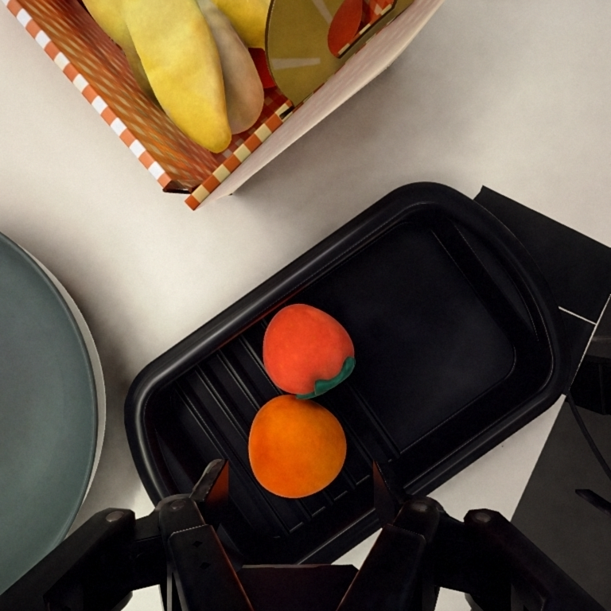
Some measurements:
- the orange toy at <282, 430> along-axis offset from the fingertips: 1.1 centimetres.
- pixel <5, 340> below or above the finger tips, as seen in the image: Above.
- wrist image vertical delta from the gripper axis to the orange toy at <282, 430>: Up: 1.7 centimetres.
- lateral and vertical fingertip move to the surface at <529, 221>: Right: 14.9 centimetres, then up: 13.9 centimetres.
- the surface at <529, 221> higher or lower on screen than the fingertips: Higher.
